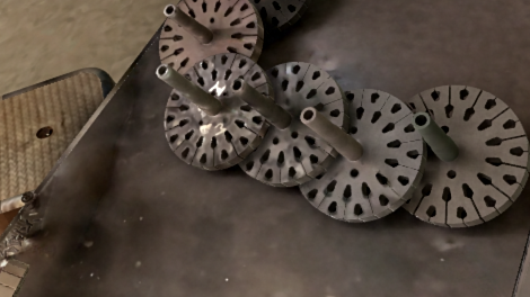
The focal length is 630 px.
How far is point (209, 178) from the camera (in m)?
0.65
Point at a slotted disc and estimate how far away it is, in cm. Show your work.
Position in the image: (474, 155)
Edge pixels: (465, 227), (468, 86)
Size in pixels = √((468 - 465)² + (227 - 86)²) = 141 px
Real size ≈ 12.6 cm
Distance from the camera = focal length · real size / size in pixels = 630 · 12.6 / 141 = 56.3 cm
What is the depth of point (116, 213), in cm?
64.8
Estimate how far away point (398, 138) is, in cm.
56.7
